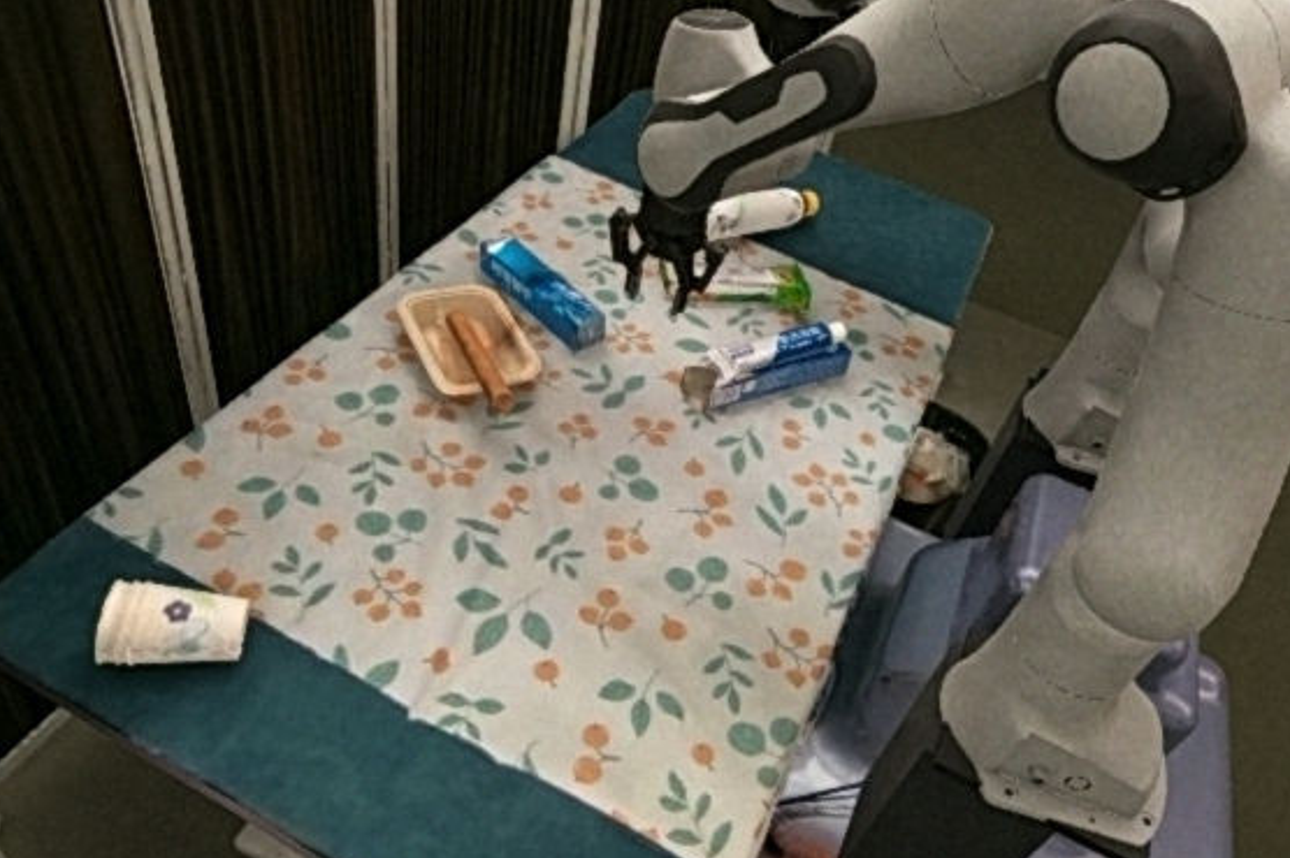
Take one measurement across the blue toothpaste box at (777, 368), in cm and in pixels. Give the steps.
Actual size ≈ 23.1 cm
Opposite edges: (682, 393), (850, 350)
Apparent size = √((850 - 682)² + (393 - 350)²) = 173 px
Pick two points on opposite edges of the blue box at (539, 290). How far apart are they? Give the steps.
Actual size ≈ 21.6 cm
Opposite edges: (482, 241), (600, 342)
Apparent size = √((600 - 482)² + (342 - 241)²) = 155 px
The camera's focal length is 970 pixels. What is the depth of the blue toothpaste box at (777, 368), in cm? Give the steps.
Depth = focal length × actual size / apparent size = 970 × 23.1 / 173 = 129.5 cm
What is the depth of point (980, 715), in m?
0.904
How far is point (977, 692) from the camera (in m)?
0.910
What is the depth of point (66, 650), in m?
0.840
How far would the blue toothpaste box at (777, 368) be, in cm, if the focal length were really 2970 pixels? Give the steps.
Depth = focal length × actual size / apparent size = 2970 × 23.1 / 173 = 396.6 cm
